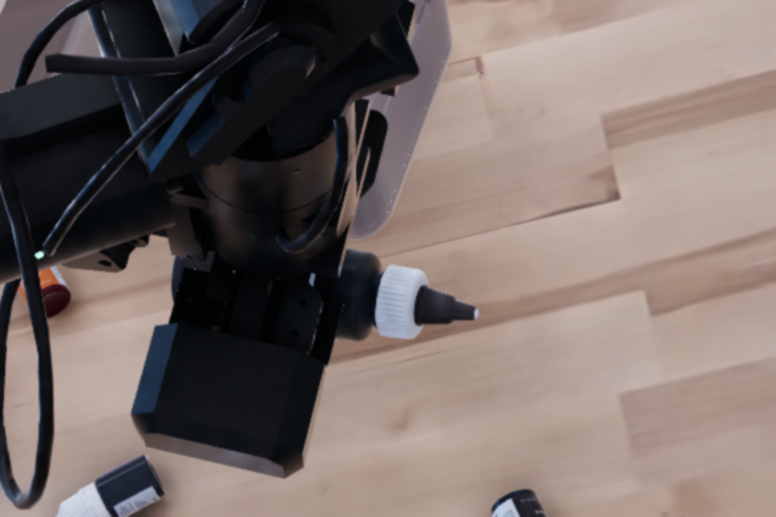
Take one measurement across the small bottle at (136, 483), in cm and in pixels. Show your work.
True span ≈ 2.5 cm
Endpoints: (102, 502), (156, 473)
Span in the image = sqrt((156 - 102)^2 + (502 - 473)^2) = 61 px
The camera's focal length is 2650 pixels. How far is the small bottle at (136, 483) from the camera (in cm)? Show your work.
Depth = focal length * true span / span in the image = 2650 * 2.5 / 61 = 108.6 cm
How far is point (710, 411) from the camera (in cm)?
105.1
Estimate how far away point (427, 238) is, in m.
1.123
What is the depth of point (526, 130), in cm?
113.7
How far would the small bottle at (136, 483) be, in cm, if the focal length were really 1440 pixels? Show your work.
Depth = focal length * true span / span in the image = 1440 * 2.5 / 61 = 59.0 cm
